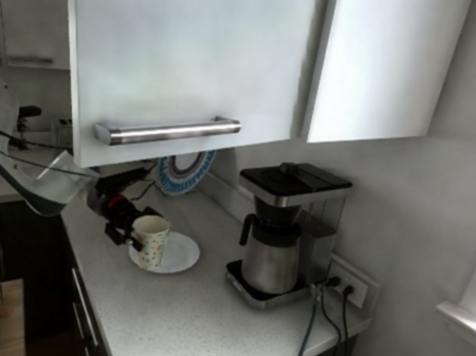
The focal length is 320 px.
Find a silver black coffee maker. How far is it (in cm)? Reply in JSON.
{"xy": [313, 265], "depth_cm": 89.3}
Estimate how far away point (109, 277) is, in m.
0.92
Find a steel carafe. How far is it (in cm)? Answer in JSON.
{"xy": [264, 273], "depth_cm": 84.2}
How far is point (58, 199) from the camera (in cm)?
78.4
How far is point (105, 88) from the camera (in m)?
0.31
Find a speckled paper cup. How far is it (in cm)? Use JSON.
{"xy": [151, 255], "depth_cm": 76.8}
